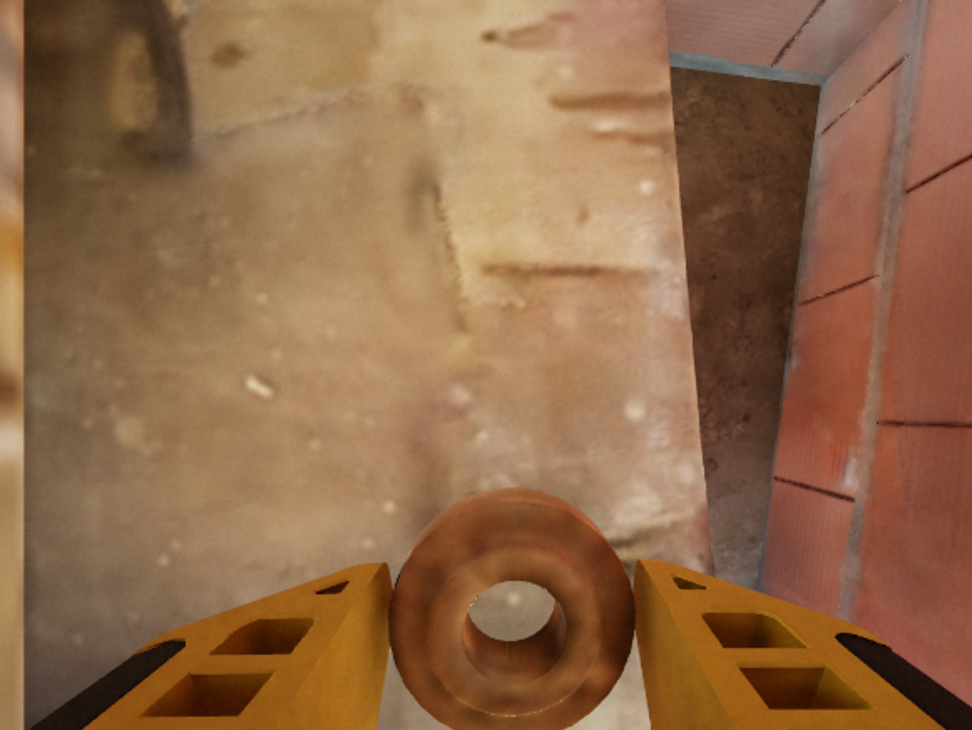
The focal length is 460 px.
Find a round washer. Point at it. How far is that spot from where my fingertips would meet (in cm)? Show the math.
Where the fingertips would meet: pixel (512, 576), depth ≈ 9.2 cm
Round washer: pixel (536, 536), depth ≈ 8.1 cm
Forward = object depth - fingertip depth = 8.1 - 9.2 = -1.1 cm
Right of the fingertips ≈ 0.4 cm
Down from the fingertips ≈ -1.1 cm
Straight-line distance = √(forward² + right² + down²) = √((-1.1)² + 0.4² + (-1.1)²) = 1.6 cm
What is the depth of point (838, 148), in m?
0.73
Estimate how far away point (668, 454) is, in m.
0.11
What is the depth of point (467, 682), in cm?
8.0
